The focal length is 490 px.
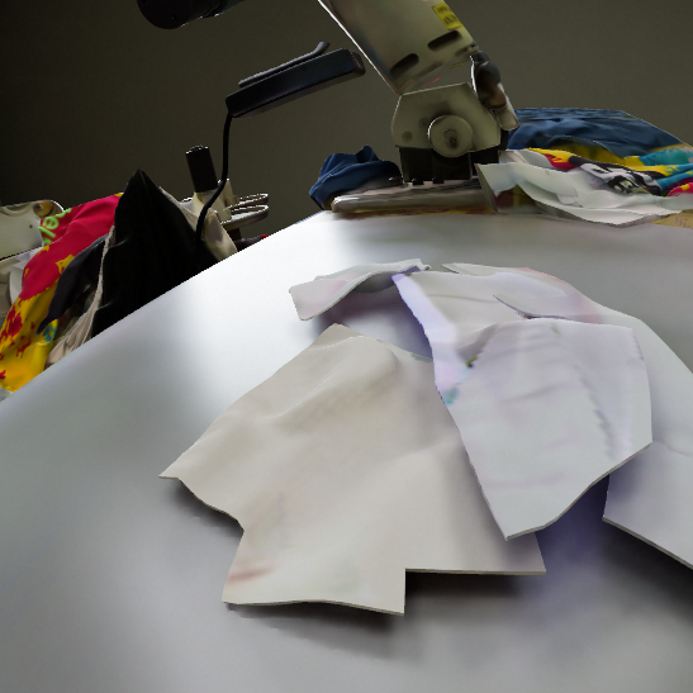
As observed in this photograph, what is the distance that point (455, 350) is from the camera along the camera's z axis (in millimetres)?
98

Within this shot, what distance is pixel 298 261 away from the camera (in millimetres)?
260

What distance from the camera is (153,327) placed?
20.2 centimetres

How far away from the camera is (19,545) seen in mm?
83

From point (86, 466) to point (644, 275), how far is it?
21.1cm

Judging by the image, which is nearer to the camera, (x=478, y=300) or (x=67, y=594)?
(x=67, y=594)

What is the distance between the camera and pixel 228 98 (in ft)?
1.192

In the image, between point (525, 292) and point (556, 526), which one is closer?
point (556, 526)

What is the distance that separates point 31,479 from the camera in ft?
0.350

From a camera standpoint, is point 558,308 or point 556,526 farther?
point 558,308

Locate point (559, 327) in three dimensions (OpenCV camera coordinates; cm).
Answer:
(4.2, -0.5, 9.2)

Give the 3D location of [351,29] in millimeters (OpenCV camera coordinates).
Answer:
(9, -234, 314)

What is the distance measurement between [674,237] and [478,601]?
26.9cm

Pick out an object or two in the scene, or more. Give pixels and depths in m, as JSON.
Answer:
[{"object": "electric cloth cutter", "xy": [449, 153], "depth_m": 0.346}, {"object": "cream fabric offcut", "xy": [360, 432], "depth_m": 0.099}, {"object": "folded white offcut", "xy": [547, 421], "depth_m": 0.067}]

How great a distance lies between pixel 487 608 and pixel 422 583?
11mm

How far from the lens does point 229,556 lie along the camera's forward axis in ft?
0.246

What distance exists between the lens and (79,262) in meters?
0.464
